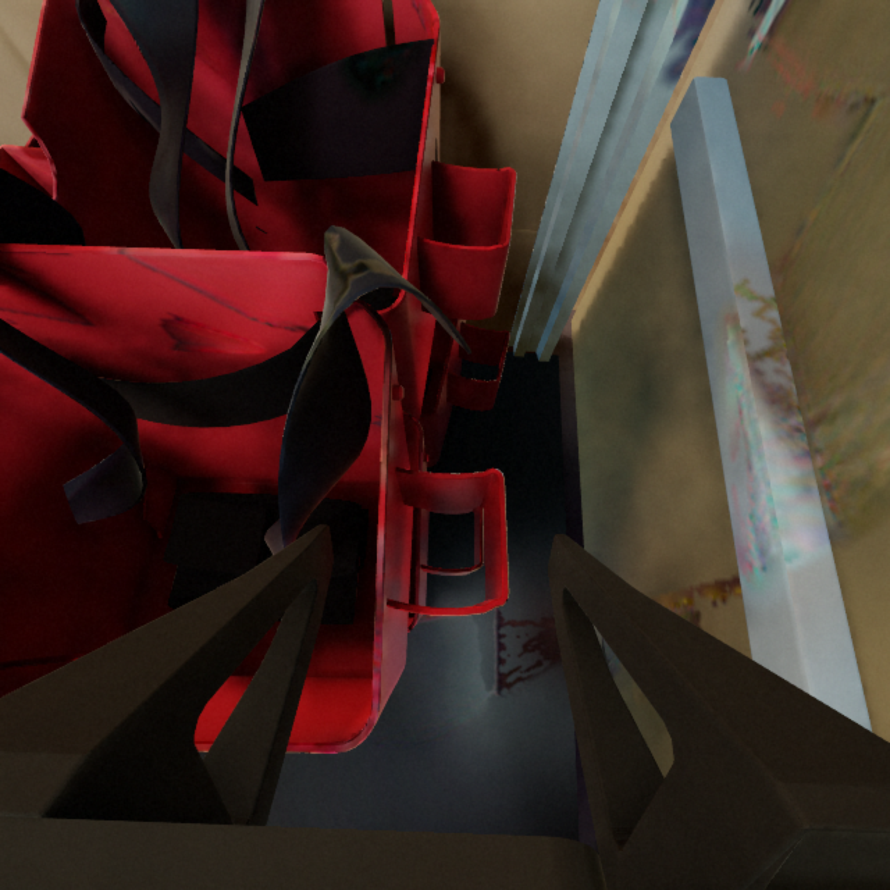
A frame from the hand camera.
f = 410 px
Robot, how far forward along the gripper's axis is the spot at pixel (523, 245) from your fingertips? 24.4 cm.
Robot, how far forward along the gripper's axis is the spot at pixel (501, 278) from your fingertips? 9.5 cm.
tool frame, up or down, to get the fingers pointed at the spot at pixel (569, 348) Down.
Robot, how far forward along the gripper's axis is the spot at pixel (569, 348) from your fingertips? 32.6 cm.
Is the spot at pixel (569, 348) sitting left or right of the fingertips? Right.
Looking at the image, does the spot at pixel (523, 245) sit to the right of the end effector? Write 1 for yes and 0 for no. 1
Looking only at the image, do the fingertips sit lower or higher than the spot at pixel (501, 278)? Lower.
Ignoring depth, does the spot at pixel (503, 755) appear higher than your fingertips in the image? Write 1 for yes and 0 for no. 0.
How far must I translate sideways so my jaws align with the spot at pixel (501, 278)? 2.3 cm to the right.
